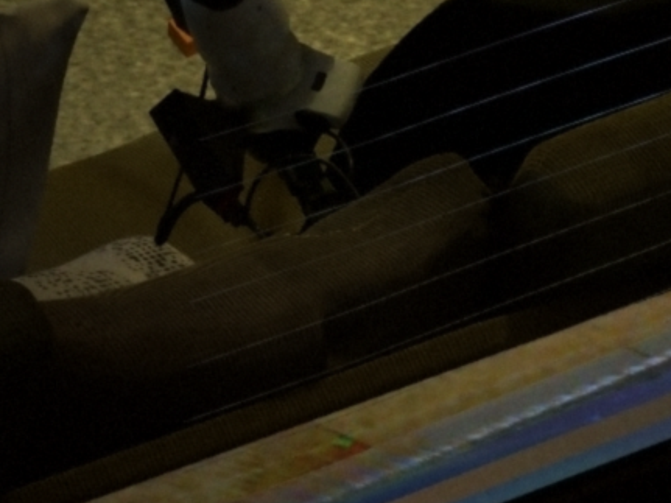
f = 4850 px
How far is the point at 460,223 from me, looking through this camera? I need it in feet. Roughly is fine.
14

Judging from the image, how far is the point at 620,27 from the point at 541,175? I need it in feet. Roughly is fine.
1

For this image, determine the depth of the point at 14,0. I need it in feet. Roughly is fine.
20

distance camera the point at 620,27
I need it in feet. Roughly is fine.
14

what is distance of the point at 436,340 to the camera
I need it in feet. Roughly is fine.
13

